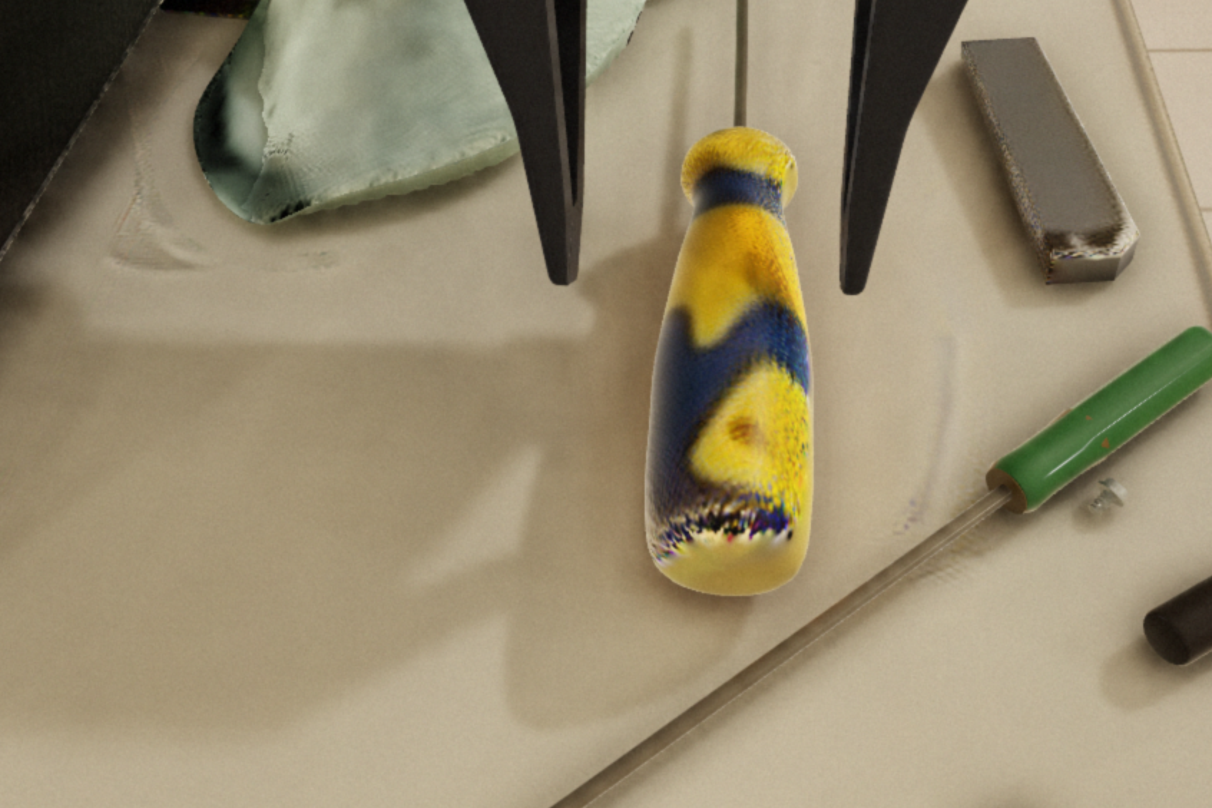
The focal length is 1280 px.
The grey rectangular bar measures 2.0 cm across.
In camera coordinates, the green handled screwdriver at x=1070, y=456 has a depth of 23.6 cm.
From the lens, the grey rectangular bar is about 27.6 cm away.
